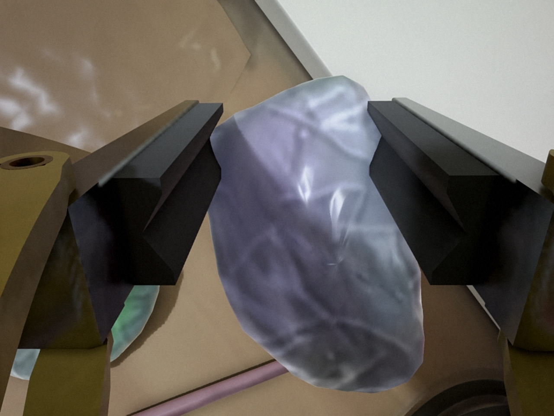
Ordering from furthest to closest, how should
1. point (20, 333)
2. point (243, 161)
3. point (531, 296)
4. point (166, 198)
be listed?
point (243, 161) > point (166, 198) > point (531, 296) > point (20, 333)

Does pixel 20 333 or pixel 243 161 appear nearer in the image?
pixel 20 333

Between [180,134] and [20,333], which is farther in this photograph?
[180,134]

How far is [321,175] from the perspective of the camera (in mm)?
118

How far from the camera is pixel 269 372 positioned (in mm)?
195

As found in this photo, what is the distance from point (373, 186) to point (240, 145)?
42 millimetres

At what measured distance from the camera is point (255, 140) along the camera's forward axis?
0.118 metres

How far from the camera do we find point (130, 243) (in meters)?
0.066

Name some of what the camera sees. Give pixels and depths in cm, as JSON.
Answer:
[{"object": "pink pen", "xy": [201, 396], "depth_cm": 18.9}]

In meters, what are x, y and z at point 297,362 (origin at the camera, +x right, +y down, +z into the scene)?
(0.007, 0.048, 0.124)

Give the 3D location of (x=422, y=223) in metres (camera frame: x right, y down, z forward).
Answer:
(0.028, 0.003, 0.078)

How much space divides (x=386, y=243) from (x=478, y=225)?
0.192 ft

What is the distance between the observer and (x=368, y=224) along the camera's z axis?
12.0 centimetres

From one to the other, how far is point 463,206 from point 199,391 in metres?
0.170

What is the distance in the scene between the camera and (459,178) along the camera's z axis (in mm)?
61

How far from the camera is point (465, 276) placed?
6.8 centimetres

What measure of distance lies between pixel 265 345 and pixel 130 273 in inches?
2.65

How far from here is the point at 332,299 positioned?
0.118 m
